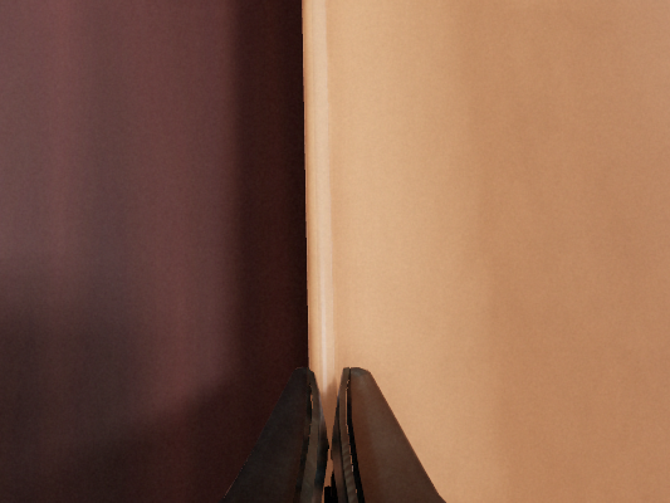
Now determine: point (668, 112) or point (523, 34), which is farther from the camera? point (668, 112)
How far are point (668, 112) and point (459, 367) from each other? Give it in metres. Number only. 0.105
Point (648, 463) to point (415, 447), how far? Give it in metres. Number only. 0.064
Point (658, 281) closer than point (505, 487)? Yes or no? no
